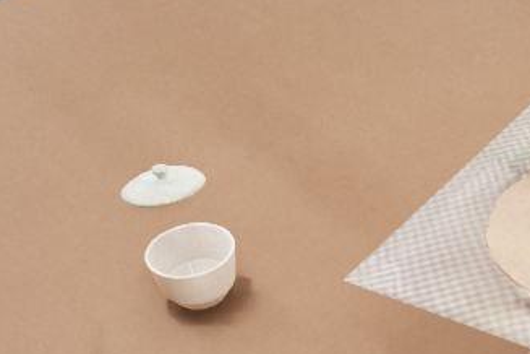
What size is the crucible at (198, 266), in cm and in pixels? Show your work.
Physical size: about 4.1 cm
Endpoints: (147, 266), (235, 266)
Apparent size = 235 - 147 = 88 px
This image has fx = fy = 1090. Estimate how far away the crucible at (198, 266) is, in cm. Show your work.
Depth = focal length * physical size / apparent size = 1090 * 4.1 / 88 = 50.8 cm
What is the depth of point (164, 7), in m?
0.844
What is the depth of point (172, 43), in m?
0.786
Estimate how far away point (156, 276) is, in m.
0.508
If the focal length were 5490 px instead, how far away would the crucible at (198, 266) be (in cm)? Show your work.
Depth = focal length * physical size / apparent size = 5490 * 4.1 / 88 = 255.8 cm
